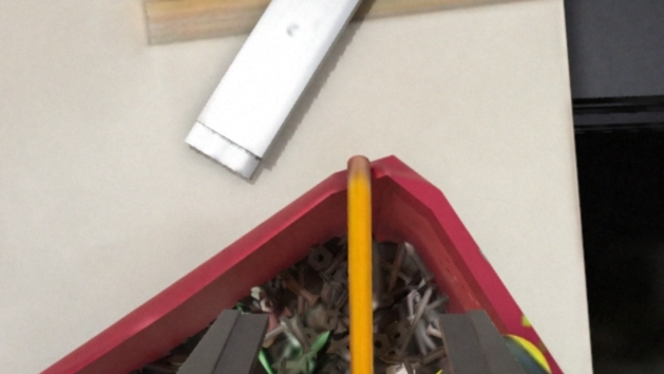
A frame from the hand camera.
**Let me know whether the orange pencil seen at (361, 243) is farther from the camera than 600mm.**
No

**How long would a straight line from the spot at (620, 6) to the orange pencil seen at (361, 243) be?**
distance from the spot at (620, 6) to the orange pencil seen at (361, 243) is roughly 454mm

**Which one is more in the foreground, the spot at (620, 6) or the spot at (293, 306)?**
Of the spot at (620, 6) and the spot at (293, 306), the one in front from the camera's view is the spot at (293, 306).

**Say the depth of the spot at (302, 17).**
From where the picture was taken, the spot at (302, 17) is about 309mm away.

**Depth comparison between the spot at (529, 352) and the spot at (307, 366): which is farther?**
Checking the spot at (529, 352) against the spot at (307, 366), the farther from the camera turns out to be the spot at (307, 366).

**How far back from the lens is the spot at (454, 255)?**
In camera coordinates, the spot at (454, 255) has a depth of 234mm.

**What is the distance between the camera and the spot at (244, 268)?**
The spot at (244, 268) lies at roughly 241mm from the camera.

